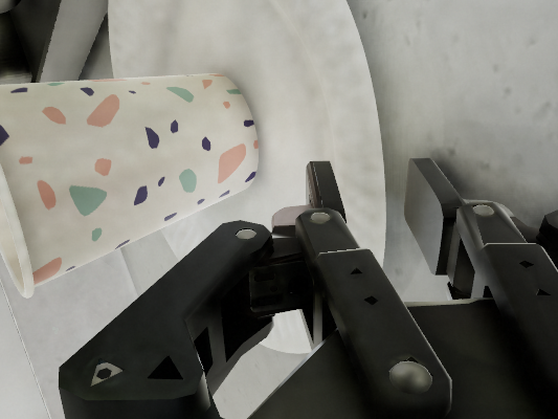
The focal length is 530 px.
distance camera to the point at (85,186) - 192 millimetres
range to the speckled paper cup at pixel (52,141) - 186 millimetres
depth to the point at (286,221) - 138 millimetres
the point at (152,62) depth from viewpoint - 301 millimetres
